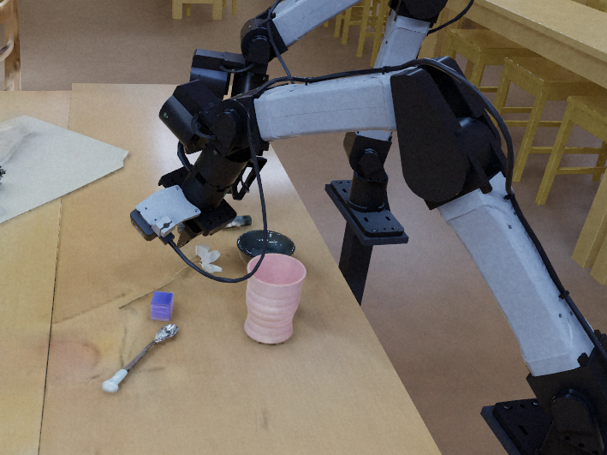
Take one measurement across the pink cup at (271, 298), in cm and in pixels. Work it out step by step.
Real size ≈ 12.1 cm
Endpoints: (261, 342), (282, 254)
Size in pixels = sqrt((282 - 261)^2 + (342 - 254)^2) = 90 px
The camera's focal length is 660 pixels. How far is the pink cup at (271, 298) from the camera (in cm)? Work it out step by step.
Distance = focal length * real size / size in pixels = 660 * 12.1 / 90 = 88.7 cm
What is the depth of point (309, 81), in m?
0.723
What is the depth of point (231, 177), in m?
0.845
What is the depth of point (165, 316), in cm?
91.5
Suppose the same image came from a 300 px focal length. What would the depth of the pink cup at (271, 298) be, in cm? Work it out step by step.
Distance = focal length * real size / size in pixels = 300 * 12.1 / 90 = 40.3 cm
